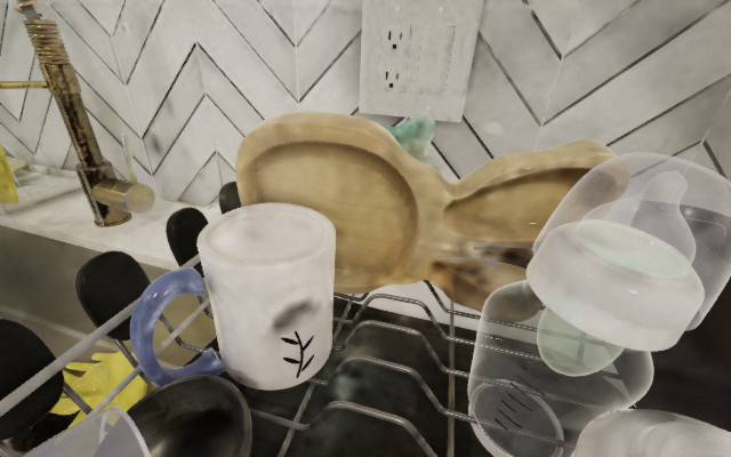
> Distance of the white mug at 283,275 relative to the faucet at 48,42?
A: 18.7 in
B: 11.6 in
A: 18.7 in
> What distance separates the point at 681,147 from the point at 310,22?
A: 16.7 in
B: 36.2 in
A: 16.7 in
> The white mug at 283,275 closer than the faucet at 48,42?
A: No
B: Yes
B: Yes
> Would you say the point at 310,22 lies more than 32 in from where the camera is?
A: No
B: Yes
A: No
